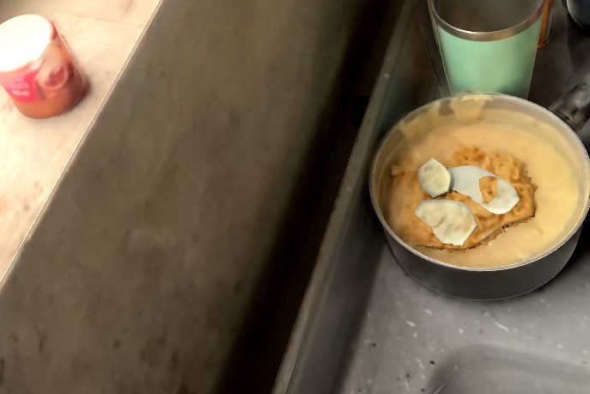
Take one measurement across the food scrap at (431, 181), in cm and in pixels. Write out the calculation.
Actual span: about 2.4 cm
Opposite edges: (423, 188), (447, 170)
Span in pixels = sqrt((447 - 423)^2 + (188 - 170)^2) = 30 px
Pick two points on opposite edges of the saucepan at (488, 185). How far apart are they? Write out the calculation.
Actual span: about 17.7 cm
Opposite edges: (473, 93), (508, 297)
Span in pixels = sqrt((508 - 473)^2 + (297 - 93)^2) = 207 px
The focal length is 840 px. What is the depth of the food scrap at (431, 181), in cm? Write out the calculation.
Depth = focal length * actual span / span in pixels = 840 * 2.4 / 30 = 67.2 cm
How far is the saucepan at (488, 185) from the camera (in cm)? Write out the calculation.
Depth = focal length * actual span / span in pixels = 840 * 17.7 / 207 = 71.8 cm
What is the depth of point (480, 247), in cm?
66.3
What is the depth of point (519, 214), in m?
0.662
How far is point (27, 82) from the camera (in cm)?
43.1
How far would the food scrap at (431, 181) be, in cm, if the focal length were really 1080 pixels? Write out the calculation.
Depth = focal length * actual span / span in pixels = 1080 * 2.4 / 30 = 86.4 cm
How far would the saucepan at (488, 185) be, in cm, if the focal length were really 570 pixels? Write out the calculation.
Depth = focal length * actual span / span in pixels = 570 * 17.7 / 207 = 48.7 cm
